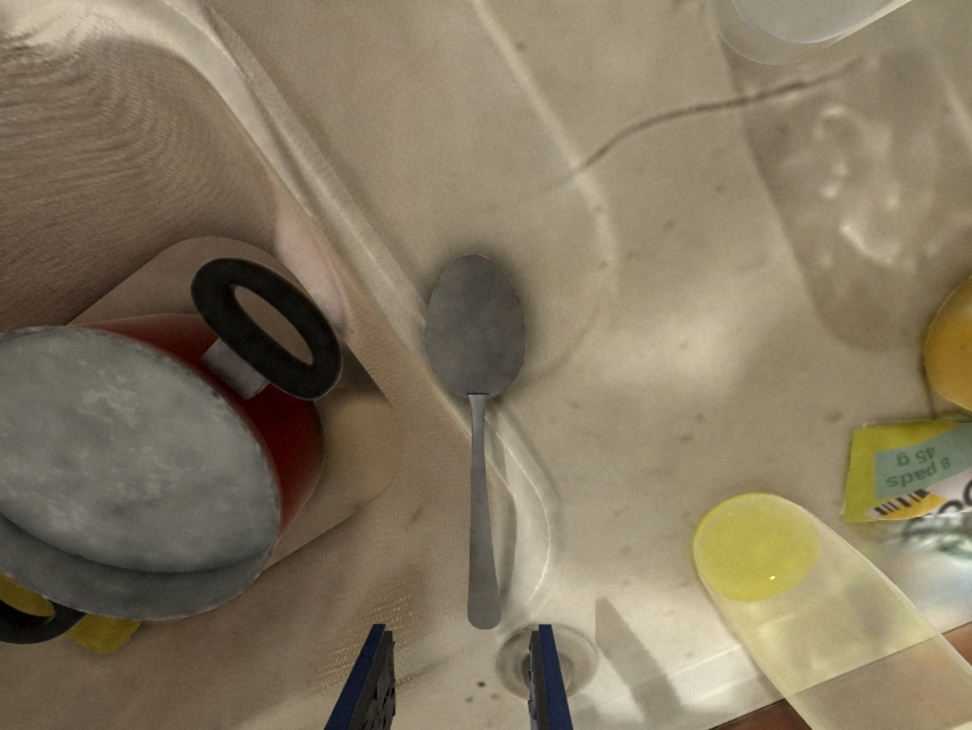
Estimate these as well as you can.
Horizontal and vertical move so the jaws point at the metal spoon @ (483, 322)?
0.3 centimetres to the right and 9.5 centimetres up.
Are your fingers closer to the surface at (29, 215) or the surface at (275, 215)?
The surface at (275, 215) is the closer one.
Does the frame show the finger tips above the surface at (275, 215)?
No.
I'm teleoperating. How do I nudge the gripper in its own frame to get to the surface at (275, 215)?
The TCP reaches the surface at (275, 215) after a tool-frame translation of 12.0 centimetres to the left, 15.3 centimetres up and 13.8 centimetres forward.
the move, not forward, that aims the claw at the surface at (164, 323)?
18.7 centimetres to the left and 9.1 centimetres up, then it's aligned.
